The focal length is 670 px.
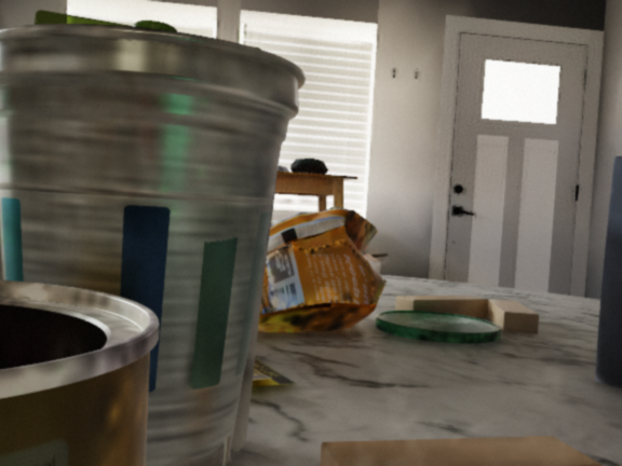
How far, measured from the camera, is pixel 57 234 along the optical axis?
16.7 centimetres

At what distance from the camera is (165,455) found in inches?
7.06

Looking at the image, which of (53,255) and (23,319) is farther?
(53,255)

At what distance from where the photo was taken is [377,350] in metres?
0.400

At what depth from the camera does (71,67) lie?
0.515 feet

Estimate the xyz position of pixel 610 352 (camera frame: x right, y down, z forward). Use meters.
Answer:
(0.153, 0.061, 0.345)

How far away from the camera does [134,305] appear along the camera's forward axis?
0.123 metres

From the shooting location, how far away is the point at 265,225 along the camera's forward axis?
197 millimetres

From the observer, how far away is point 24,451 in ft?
0.251

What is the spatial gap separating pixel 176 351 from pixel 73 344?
0.138 feet

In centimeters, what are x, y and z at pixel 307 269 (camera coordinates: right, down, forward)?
(-0.2, 2.3, 42.3)

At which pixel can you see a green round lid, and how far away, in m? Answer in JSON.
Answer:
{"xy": [436, 325], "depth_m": 0.462}

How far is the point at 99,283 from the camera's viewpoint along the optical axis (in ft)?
0.549

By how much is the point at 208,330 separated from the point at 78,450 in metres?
0.096

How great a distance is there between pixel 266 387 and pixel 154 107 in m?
0.174

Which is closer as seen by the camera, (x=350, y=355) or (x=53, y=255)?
(x=53, y=255)

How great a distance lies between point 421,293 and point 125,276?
1.819ft

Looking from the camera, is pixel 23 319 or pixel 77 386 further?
pixel 23 319
